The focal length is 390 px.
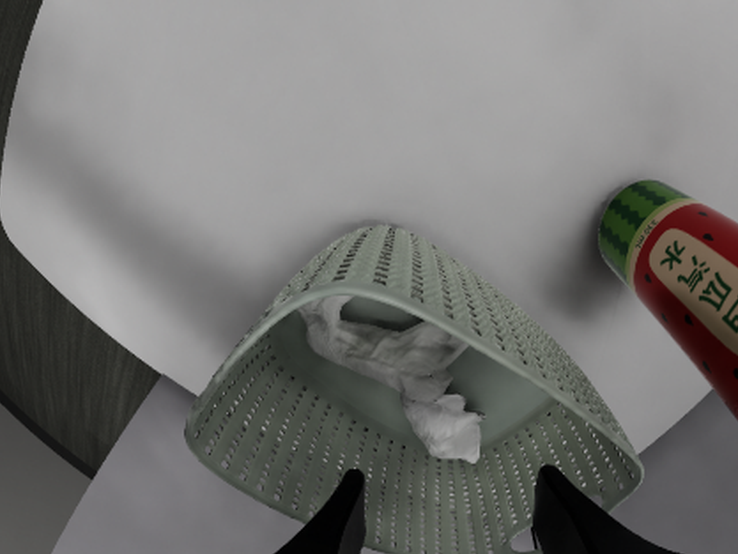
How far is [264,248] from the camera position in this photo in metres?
0.216

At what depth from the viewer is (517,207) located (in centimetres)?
18.8

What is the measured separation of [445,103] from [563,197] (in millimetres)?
78

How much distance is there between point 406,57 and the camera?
160 mm

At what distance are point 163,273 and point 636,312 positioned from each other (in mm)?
303

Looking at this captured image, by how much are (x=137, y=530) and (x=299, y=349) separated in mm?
165

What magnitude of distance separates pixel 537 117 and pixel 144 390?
1783 mm

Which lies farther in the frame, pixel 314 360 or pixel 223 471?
pixel 314 360

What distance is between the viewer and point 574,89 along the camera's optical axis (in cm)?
15.5

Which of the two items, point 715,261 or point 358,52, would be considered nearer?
point 715,261

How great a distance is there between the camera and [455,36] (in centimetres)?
15.2

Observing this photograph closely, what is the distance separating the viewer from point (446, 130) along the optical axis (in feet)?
0.570

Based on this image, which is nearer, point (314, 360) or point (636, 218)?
point (636, 218)

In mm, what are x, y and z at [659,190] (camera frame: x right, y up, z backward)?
(138, 37, -148)

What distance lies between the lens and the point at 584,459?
0.659 ft

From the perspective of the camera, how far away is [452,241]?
20.1 cm

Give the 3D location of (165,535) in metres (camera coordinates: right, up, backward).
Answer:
(-0.132, -0.165, -0.192)
